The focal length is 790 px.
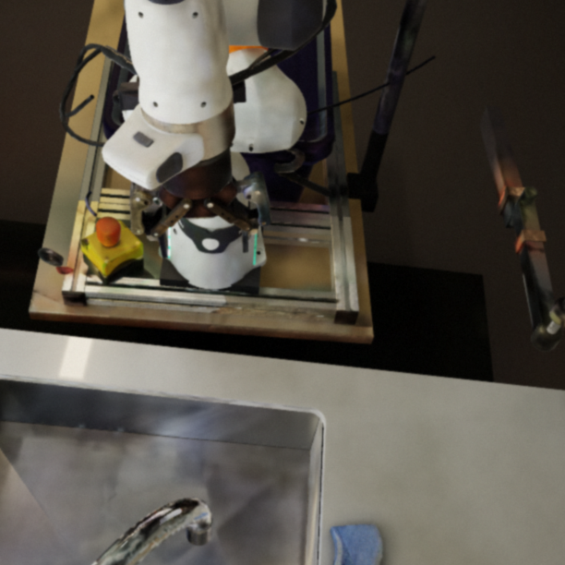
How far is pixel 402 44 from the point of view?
1269 millimetres

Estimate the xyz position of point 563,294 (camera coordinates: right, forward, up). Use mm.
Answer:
(894, 2505, -37)

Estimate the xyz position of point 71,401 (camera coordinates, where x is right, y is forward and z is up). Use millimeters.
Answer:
(-335, 1247, -188)

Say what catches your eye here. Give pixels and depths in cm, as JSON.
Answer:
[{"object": "blue sponge", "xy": [352, 561], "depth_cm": 104.8}, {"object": "faucet spout", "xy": [135, 545], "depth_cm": 68.3}, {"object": "stop button", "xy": [104, 261], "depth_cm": 129.9}]

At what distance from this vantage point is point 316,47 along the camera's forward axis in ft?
5.005

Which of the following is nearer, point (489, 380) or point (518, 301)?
point (489, 380)

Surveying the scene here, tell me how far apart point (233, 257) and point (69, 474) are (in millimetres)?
443

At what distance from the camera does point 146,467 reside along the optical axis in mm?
1296

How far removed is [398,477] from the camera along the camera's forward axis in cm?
115.2

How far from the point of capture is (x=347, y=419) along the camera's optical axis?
1.200 metres

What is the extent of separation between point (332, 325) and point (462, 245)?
1324mm

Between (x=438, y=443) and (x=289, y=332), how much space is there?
32.7cm

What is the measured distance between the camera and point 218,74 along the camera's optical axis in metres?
0.691

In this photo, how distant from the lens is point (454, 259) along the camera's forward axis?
2.546m

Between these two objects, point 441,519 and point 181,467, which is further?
point 181,467

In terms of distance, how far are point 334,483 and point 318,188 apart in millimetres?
545

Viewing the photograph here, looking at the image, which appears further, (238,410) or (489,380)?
(489,380)

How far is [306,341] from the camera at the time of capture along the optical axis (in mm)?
2298
